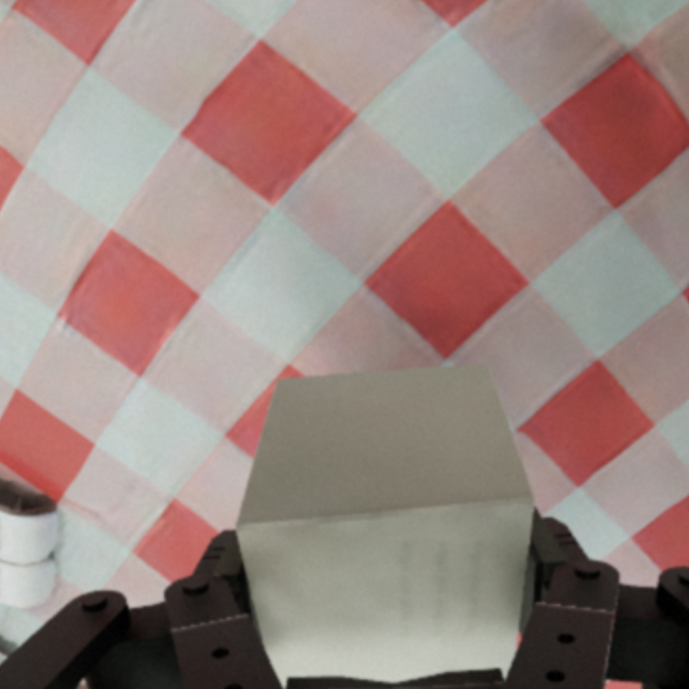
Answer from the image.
Of the pair the spot at (223, 663) and the spot at (399, 340), the one farther out is the spot at (399, 340).
The photo places the spot at (229, 16) at a depth of 7.4in.
Measured from the camera, the spot at (465, 370) sits behind the spot at (336, 582) by 1.8in.
Seen from the camera, the spot at (342, 327) lies at a depth of 9.0in.
The camera depth at the spot at (235, 131) is 8.0in.
